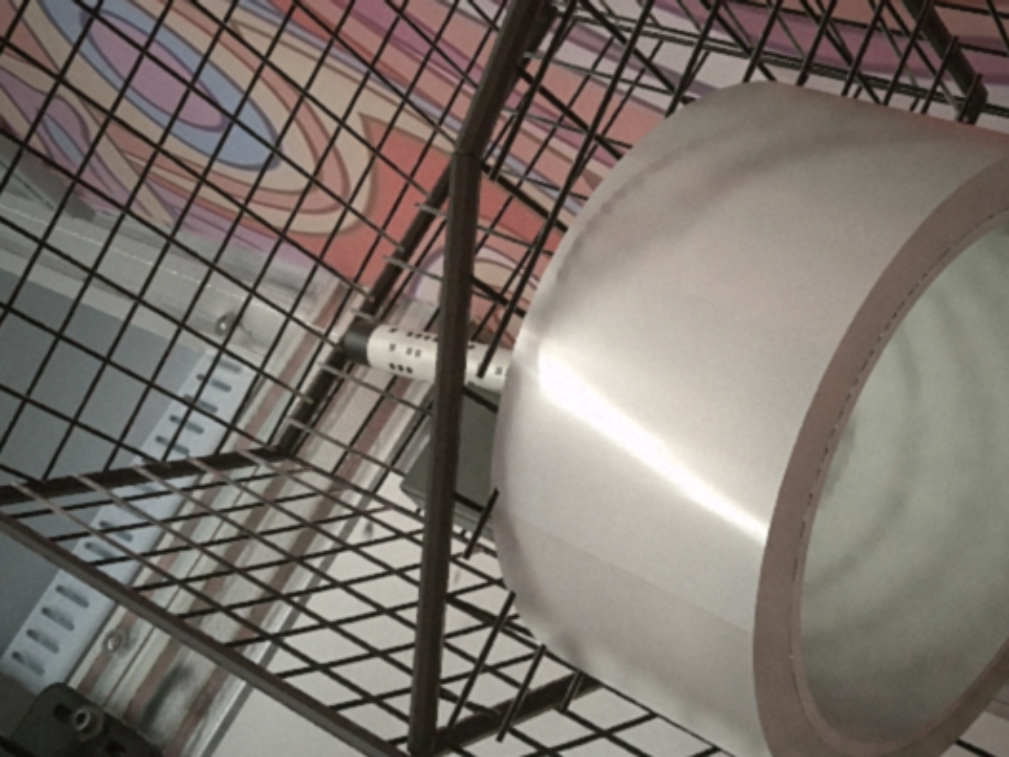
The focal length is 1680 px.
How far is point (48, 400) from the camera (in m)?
0.80
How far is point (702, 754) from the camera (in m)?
0.25
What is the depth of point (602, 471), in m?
0.21
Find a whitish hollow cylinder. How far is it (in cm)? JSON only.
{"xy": [818, 582], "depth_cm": 27.2}
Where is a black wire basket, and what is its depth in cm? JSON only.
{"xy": [434, 543], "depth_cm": 22.5}
